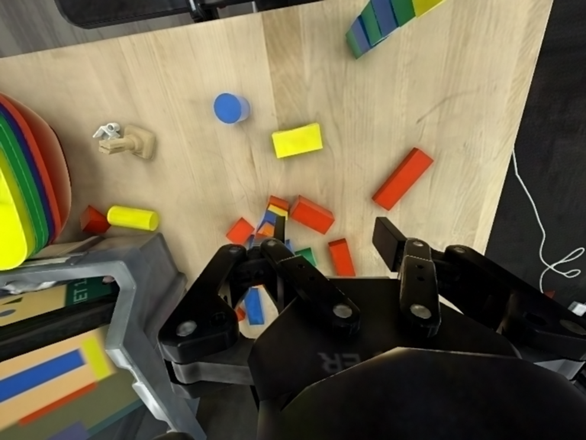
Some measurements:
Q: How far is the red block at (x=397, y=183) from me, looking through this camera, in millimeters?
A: 332
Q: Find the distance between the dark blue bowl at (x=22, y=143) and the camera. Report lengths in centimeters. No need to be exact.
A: 24
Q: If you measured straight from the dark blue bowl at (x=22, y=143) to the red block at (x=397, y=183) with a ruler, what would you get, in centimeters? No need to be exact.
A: 44
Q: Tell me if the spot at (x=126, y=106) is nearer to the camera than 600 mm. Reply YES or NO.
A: YES
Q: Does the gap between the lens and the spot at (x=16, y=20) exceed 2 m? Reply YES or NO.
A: NO
